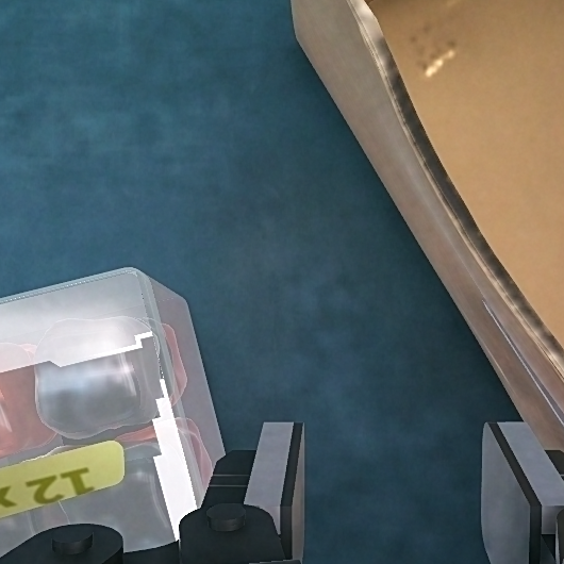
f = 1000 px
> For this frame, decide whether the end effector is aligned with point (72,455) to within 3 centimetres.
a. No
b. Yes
a. No
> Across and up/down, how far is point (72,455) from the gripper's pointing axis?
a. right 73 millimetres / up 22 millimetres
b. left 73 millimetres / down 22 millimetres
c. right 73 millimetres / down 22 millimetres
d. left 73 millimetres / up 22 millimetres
b. left 73 millimetres / down 22 millimetres
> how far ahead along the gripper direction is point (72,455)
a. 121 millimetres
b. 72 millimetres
b. 72 millimetres
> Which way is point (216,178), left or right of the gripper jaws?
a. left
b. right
a. left
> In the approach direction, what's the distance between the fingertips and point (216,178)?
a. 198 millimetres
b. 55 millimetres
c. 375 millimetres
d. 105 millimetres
a. 198 millimetres
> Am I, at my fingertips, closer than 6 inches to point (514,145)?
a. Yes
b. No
b. No
